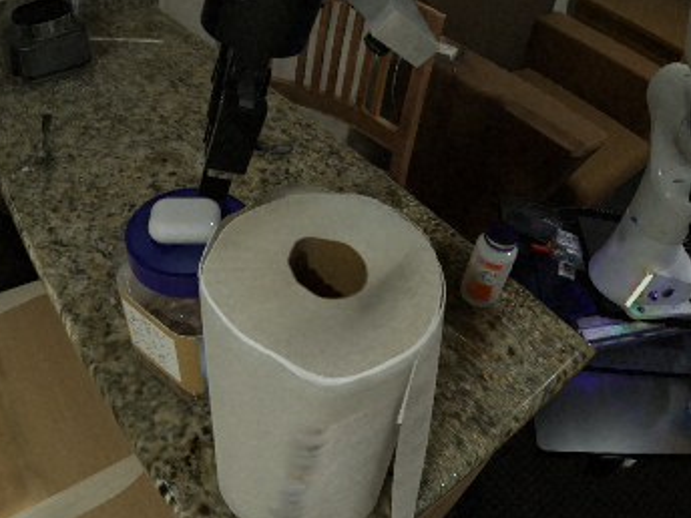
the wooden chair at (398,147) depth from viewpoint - 1.356 metres
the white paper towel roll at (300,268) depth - 0.349 metres
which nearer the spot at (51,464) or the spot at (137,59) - the spot at (51,464)
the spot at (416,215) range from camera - 0.792 metres
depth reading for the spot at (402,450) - 0.370 metres
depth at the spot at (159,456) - 0.508 metres
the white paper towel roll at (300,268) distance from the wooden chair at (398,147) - 1.054 metres
